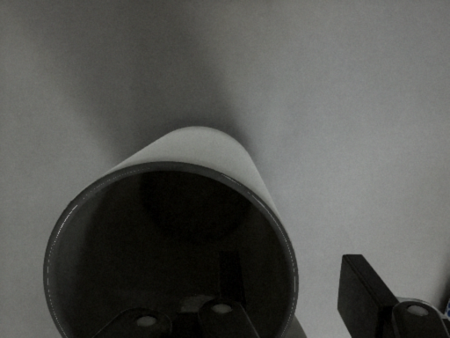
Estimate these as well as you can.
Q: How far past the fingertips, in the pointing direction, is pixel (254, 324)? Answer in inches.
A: It's 0.3 inches.
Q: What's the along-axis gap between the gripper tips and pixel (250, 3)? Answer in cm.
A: Around 11.7 centimetres to go.
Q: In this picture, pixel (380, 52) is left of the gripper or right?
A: I'm going with right.
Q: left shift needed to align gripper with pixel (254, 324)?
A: yes
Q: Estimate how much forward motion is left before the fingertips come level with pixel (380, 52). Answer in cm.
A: That'd be 11.3 centimetres.
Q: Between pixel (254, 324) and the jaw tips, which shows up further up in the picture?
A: The jaw tips are further up in the picture.
